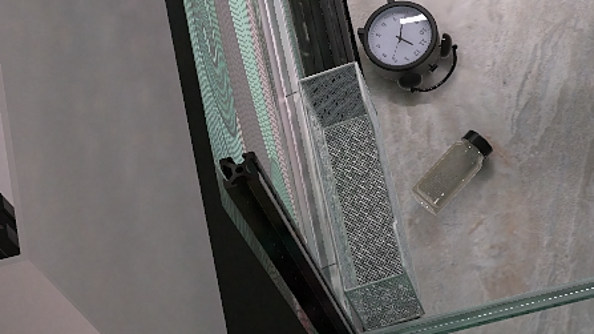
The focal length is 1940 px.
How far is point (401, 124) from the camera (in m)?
2.597
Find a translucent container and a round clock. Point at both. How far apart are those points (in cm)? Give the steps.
Translucent container: pixel (452, 161), depth ~ 251.6 cm
Round clock: pixel (400, 43), depth ~ 260.0 cm
Difference across the image ~ 16.6 cm
Depth difference = 260.0 - 251.6 = 8.4 cm
Total distance = sqrt(difference across the image**2 + depth difference**2) = sqrt(16.6**2 + 8.4**2) = 18.6 cm
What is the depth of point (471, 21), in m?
2.643
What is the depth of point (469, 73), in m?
2.612
